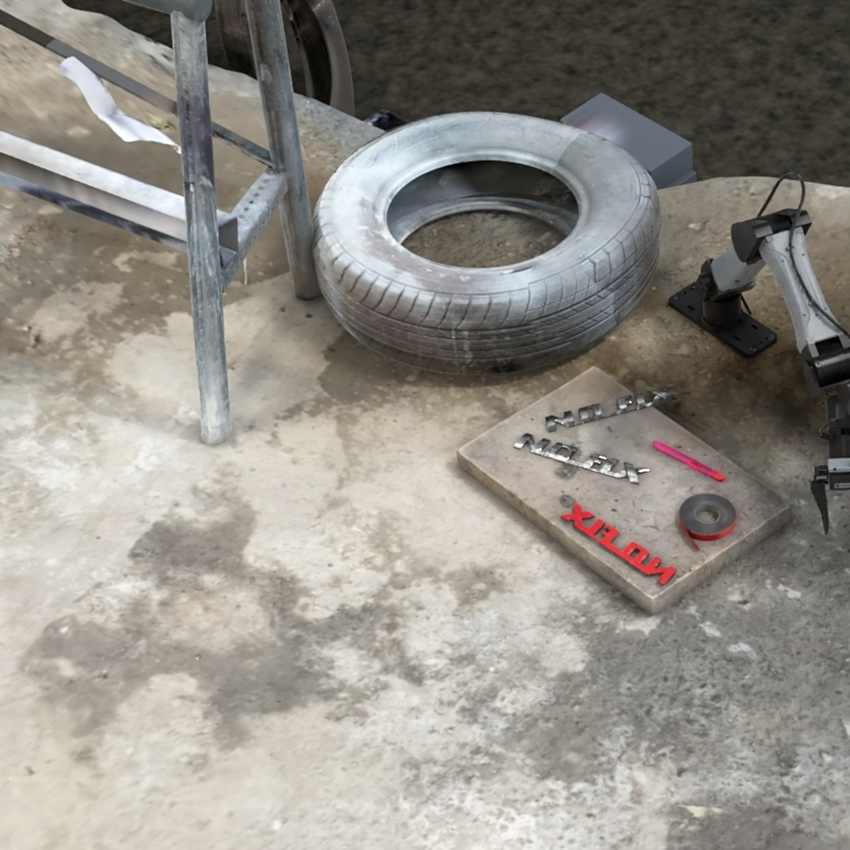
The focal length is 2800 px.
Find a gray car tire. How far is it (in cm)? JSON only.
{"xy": [488, 327], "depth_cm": 451.9}
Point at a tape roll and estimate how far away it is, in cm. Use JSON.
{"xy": [702, 502], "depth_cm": 431.0}
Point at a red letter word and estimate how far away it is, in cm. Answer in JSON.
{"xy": [652, 571], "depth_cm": 422.3}
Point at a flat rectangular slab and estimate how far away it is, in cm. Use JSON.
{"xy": [505, 466], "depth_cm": 442.4}
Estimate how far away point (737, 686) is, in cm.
410.9
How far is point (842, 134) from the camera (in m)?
5.570
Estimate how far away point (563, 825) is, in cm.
395.4
